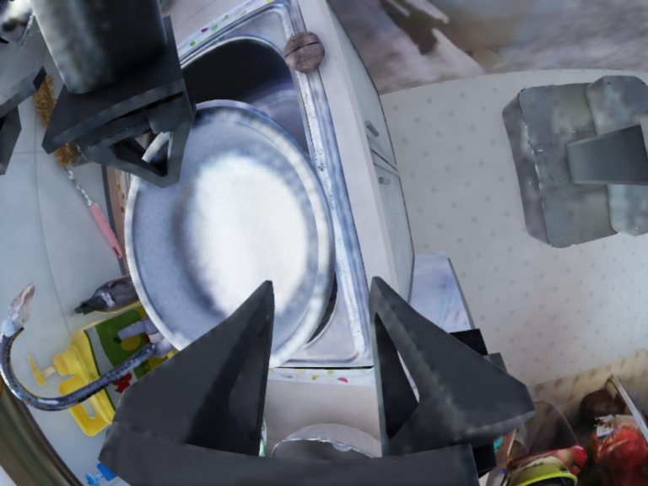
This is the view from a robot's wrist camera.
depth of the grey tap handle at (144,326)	35.7 centimetres
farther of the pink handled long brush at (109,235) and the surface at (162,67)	the pink handled long brush at (109,235)
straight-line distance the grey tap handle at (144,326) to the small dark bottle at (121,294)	8.0 centimetres
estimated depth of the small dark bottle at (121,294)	37.8 centimetres
